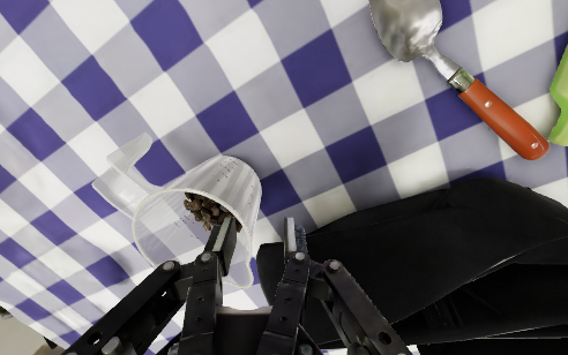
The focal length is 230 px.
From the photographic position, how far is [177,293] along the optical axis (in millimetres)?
122

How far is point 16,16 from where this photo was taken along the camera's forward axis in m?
0.188

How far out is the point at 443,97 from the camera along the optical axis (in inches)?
7.39

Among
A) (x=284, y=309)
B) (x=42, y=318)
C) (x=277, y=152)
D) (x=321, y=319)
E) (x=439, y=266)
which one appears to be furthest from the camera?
(x=42, y=318)

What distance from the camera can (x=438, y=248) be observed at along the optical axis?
0.166 m

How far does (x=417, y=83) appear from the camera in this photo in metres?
0.185

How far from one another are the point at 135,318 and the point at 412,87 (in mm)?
229

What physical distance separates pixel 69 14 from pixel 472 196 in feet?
1.136

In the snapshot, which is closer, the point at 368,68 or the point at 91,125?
the point at 368,68

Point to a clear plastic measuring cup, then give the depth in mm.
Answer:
(177, 235), 196 mm

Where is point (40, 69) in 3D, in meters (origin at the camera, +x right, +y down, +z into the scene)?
(-0.210, -0.092, 0.204)

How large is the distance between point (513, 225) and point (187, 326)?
222mm

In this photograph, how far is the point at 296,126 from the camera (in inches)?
8.11

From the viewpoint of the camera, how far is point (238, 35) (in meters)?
0.181

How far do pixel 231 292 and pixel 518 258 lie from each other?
0.939 feet

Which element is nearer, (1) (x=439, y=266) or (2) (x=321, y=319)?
(1) (x=439, y=266)

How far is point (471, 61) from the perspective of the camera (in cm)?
17.7

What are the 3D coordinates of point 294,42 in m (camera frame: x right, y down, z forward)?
(0.008, -0.102, 0.180)
